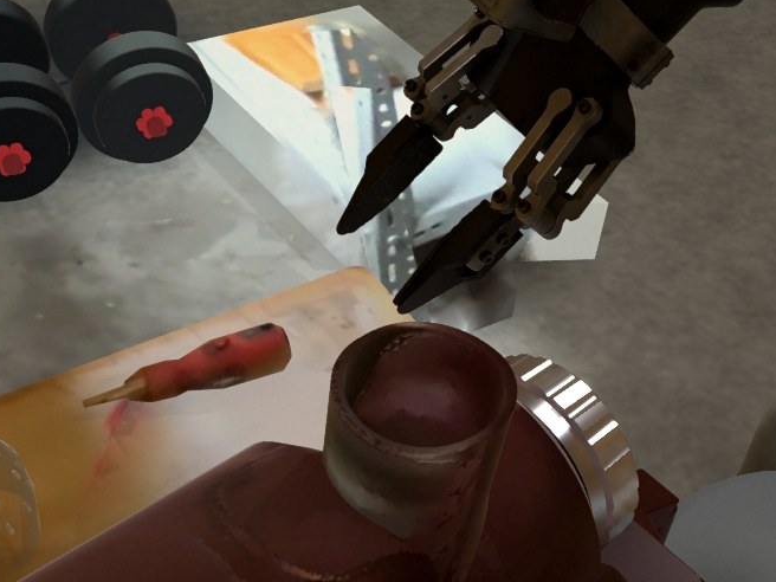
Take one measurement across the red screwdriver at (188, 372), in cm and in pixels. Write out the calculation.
Actual span ~ 9.2 cm
Edge pixels: (82, 404), (289, 342)
Span in the image = sqrt((289 - 82)**2 + (404 - 342)**2) = 216 px
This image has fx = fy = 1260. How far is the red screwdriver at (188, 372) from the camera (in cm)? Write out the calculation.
Depth = focal length * actual span / span in the image = 1260 * 9.2 / 216 = 53.7 cm
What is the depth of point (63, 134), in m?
1.692
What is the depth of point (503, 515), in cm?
29.8
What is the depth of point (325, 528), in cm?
27.0
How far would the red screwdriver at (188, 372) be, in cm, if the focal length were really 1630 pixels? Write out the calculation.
Depth = focal length * actual span / span in the image = 1630 * 9.2 / 216 = 69.4 cm
